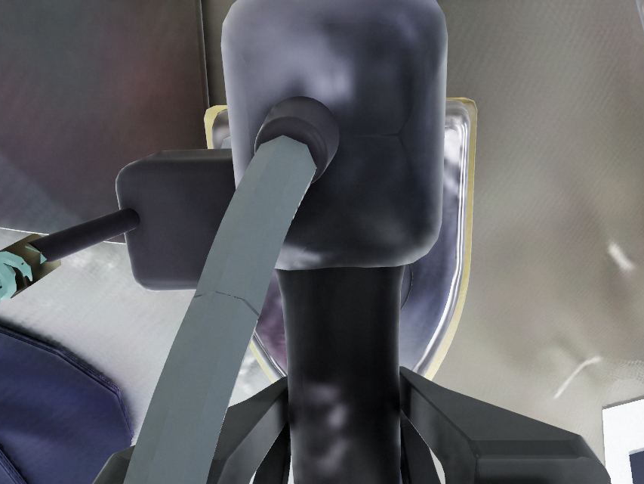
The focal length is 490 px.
Prompt: How far from the camera would you say point [464, 465] is?
Response: Around 7.6 centimetres.

Prompt: How much distance lies between point [201, 23] and the iron cord @ [260, 211], point to point?
Response: Around 20.2 centimetres.

Prompt: Need depth of the iron cord @ [260, 211] from the camera.
Response: Around 6.2 centimetres.

Prompt: For this image, determine the depth of point [560, 406].
Response: Around 34.3 centimetres.

Prompt: Could you estimate how far point [568, 306] is from the camera?
Response: Around 30.8 centimetres.

Prompt: i need the depth for point [474, 89]
Response: Around 25.2 centimetres.

